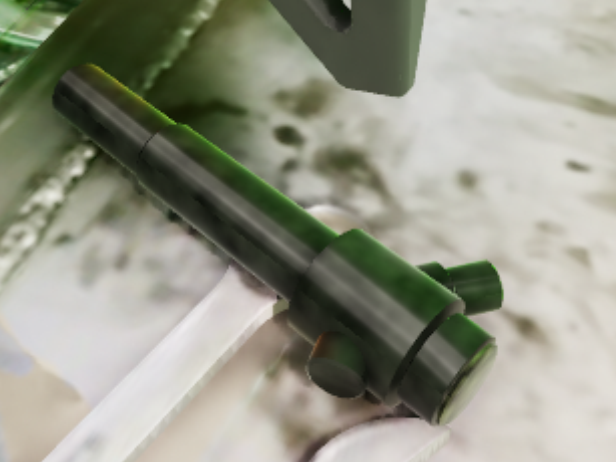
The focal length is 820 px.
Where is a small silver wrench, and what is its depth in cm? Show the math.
Pixel: (121, 440)
Endpoints: (87, 415), (135, 461)
Size in the image = √((135 - 87)² + (461 - 415)²) = 66 px
True size ≈ 1.7 cm
Depth = focal length × true size / size in the image = 820 × 1.7 / 66 = 21.1 cm
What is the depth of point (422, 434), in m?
0.203
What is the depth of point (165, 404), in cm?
21.4
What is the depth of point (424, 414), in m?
0.198
